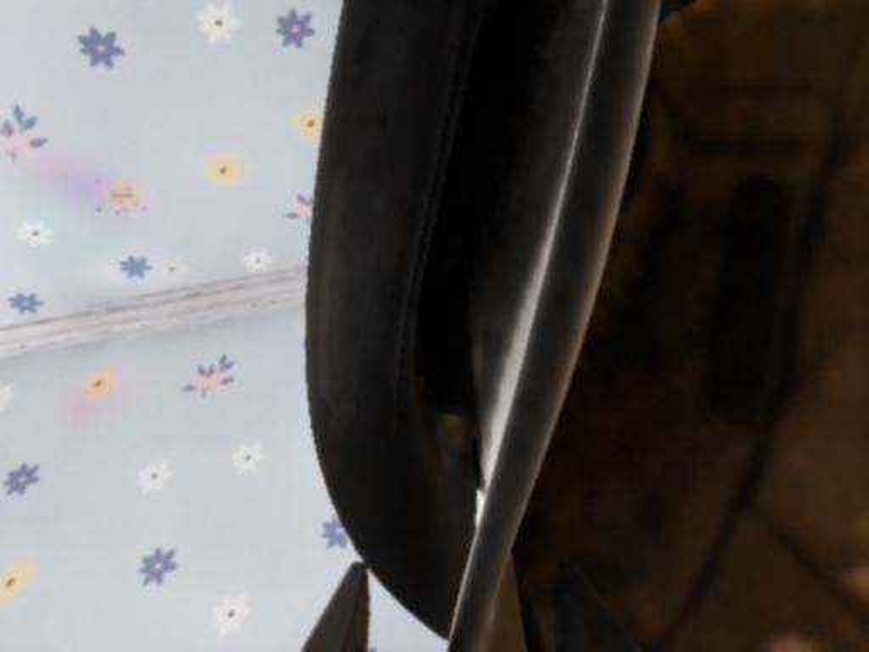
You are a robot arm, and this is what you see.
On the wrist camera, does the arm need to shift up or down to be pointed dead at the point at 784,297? up
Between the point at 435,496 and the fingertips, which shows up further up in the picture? the point at 435,496
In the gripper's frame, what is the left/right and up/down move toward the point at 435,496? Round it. 0.01 m left, 0.02 m down
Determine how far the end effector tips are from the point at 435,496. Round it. 0.05 m
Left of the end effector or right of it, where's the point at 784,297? right
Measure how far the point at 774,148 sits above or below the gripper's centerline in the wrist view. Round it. 0.08 m up
